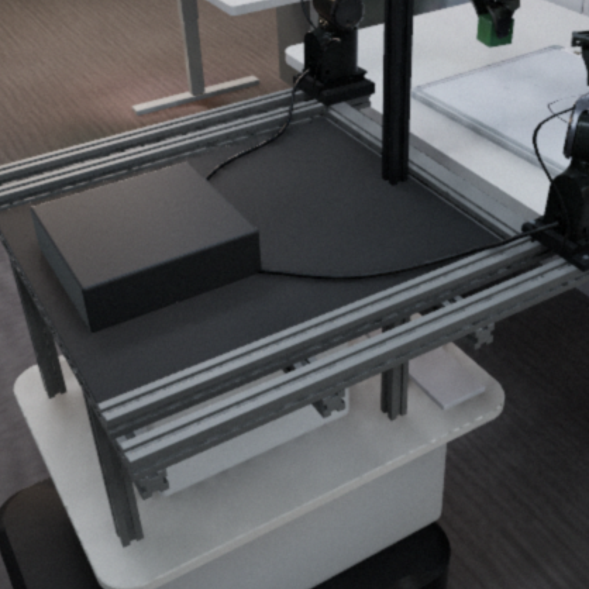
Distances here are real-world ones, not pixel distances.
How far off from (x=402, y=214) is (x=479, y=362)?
38.98 inches

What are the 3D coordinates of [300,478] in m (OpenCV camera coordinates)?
(0.010, 0.267, 1.298)

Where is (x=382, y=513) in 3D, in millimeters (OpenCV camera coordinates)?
(144, 356, 1454)

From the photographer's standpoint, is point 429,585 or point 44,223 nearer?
point 44,223

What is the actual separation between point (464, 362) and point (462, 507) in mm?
489

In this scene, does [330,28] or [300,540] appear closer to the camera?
[300,540]

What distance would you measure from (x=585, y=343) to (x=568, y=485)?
1.584ft

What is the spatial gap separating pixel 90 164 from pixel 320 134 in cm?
39.2

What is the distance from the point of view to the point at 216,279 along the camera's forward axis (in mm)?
1154

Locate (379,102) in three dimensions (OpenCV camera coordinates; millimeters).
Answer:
(165, -373, 1684)

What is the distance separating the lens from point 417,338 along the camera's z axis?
1.03 meters

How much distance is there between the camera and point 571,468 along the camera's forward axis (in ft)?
6.26

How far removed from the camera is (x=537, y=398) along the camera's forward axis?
2.08 meters

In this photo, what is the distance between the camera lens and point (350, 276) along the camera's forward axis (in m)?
1.16

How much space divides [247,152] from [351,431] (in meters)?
0.49

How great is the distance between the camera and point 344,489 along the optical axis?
1.29m

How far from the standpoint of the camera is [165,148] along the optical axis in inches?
56.75

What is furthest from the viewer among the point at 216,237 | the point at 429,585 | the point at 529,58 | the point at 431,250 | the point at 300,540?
the point at 529,58

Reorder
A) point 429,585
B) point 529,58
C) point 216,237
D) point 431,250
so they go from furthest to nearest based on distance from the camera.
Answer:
point 529,58 → point 429,585 → point 431,250 → point 216,237

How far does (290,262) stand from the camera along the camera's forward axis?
120.6cm

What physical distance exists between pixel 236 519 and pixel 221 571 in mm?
116

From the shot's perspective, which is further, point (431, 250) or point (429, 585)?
point (429, 585)

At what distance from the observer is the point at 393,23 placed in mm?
1207
